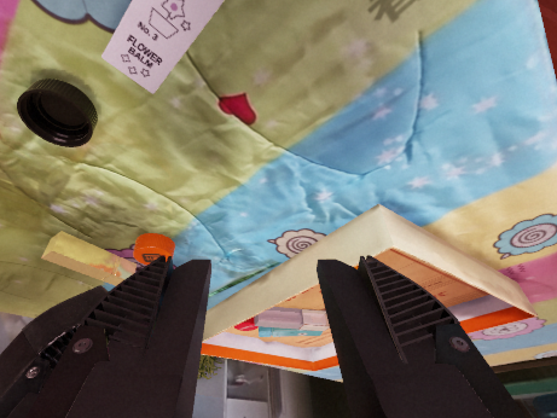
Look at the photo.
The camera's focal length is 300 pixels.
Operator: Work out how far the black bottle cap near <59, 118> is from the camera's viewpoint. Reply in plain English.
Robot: The black bottle cap near <59, 118> appears at a camera distance of 138 millimeters.
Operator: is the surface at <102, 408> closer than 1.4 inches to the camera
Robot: nope
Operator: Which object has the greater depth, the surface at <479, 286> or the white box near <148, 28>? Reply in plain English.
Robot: Comparing how far the surface at <479, 286> and the white box near <148, 28> are from the camera, the farther is the surface at <479, 286>.
